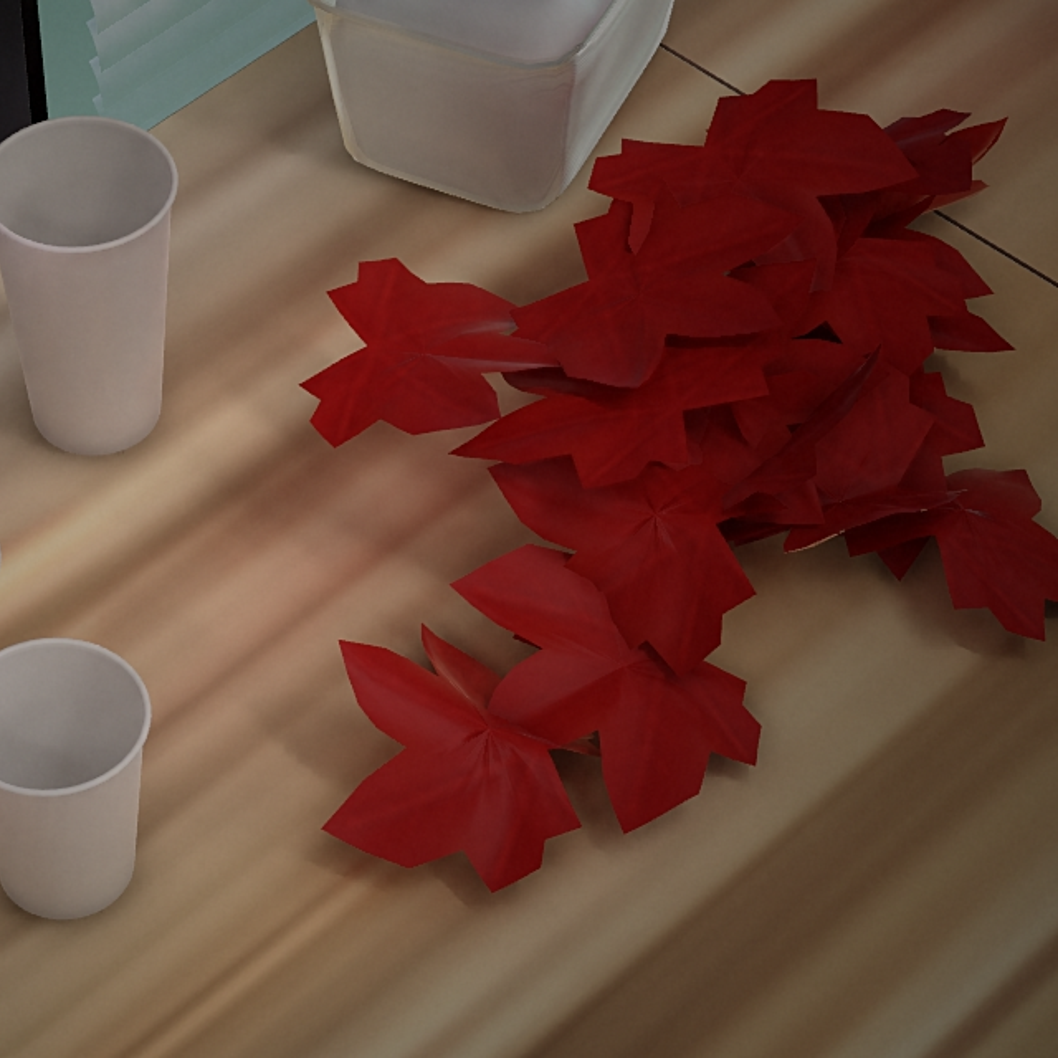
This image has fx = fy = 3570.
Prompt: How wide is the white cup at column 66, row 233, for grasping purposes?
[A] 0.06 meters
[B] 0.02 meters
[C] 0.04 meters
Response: [A] 0.06 meters

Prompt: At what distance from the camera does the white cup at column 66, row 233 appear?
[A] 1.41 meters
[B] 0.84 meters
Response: [A] 1.41 meters

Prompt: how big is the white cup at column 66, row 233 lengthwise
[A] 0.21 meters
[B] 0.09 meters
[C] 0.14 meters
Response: [C] 0.14 meters

